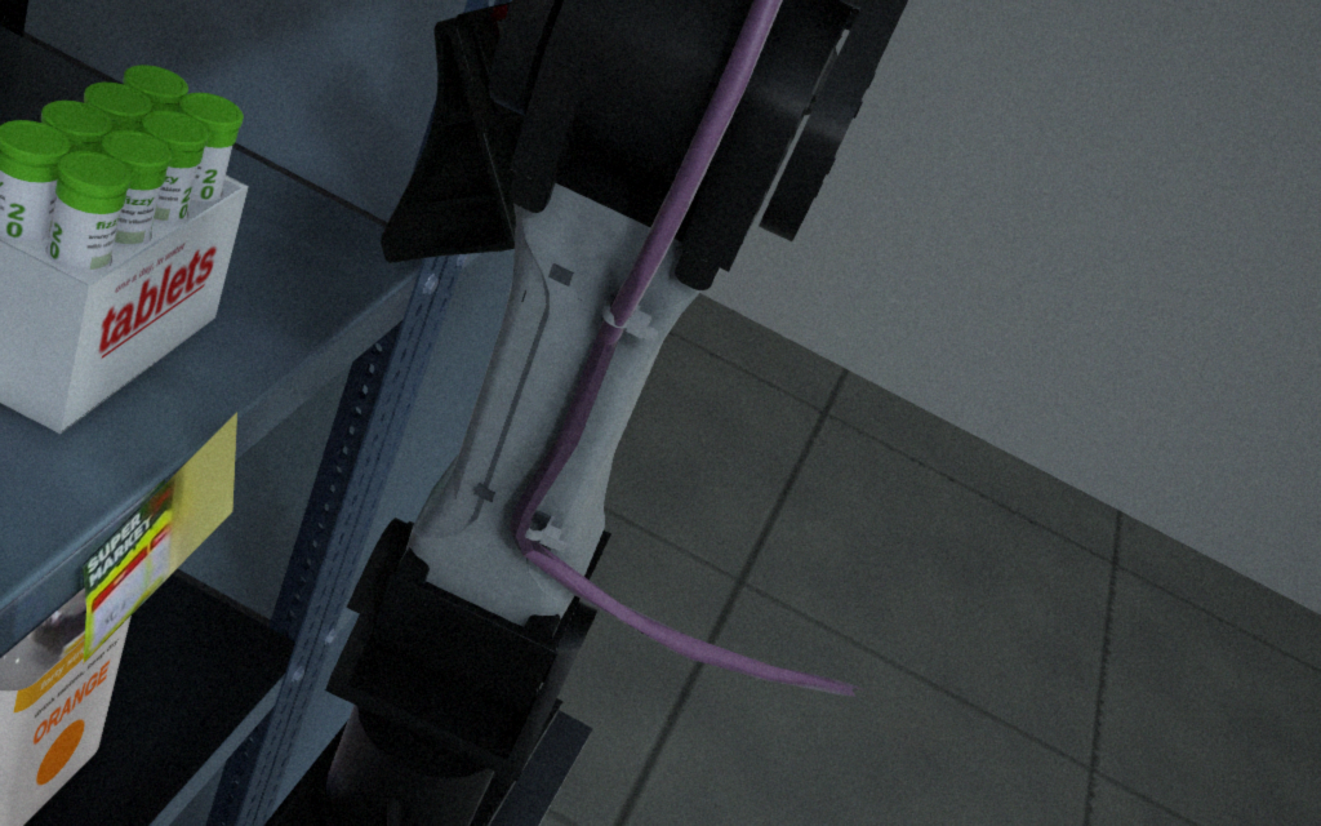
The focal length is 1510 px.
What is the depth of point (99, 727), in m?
1.05
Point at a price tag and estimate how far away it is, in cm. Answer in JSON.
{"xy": [177, 533], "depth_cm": 78.3}
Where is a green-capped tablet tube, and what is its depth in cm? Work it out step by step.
Pixel: (78, 244)
Edge pixels: (70, 269), (99, 153)
Apparent size = √((99 - 70)² + (269 - 153)²) = 120 px
Physical size ≈ 5.6 cm
Distance = focal length × physical size / apparent size = 1510 × 5.6 / 120 = 70.5 cm
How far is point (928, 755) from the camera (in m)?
2.17
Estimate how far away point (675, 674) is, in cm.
210.6
